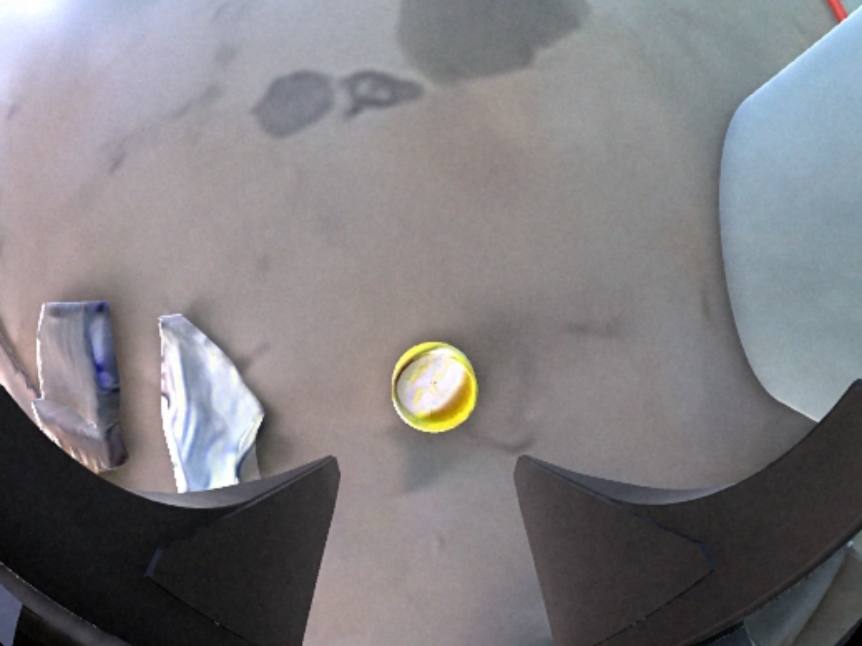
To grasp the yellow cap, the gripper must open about 3.7 cm.
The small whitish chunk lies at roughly 16.7 cm from the camera.
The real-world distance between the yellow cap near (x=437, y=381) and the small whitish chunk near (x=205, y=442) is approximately 13.0 cm.
